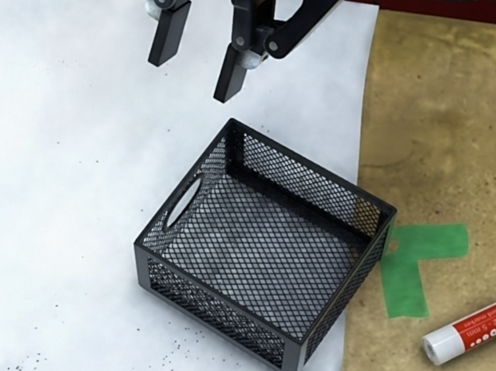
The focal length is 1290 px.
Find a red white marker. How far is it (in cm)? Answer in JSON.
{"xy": [439, 346], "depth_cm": 72.8}
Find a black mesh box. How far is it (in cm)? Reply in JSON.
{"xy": [289, 199], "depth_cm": 79.1}
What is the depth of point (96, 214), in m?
0.806
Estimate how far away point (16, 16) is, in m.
0.874
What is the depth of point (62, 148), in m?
0.828
